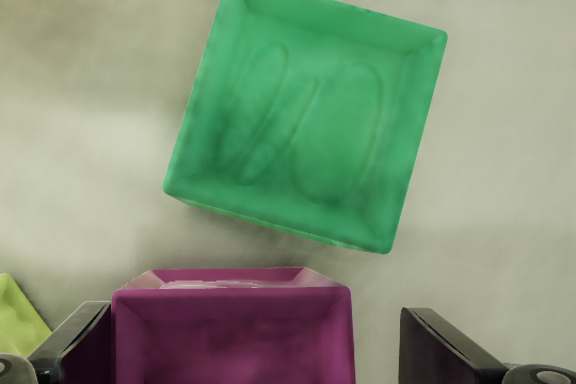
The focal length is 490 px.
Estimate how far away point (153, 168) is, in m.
0.17
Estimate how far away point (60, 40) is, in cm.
17.0
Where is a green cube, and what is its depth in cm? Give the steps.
Position in the image: (314, 85)
Edge pixels: (194, 84), (419, 146)
Size in pixels = √((419 − 194)² + (146 − 84)²) = 233 px
Physical size ≈ 5.3 cm
Distance from the camera = focal length × physical size / size in pixels = 490 × 5.3 / 233 = 11.1 cm
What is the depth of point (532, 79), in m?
0.17
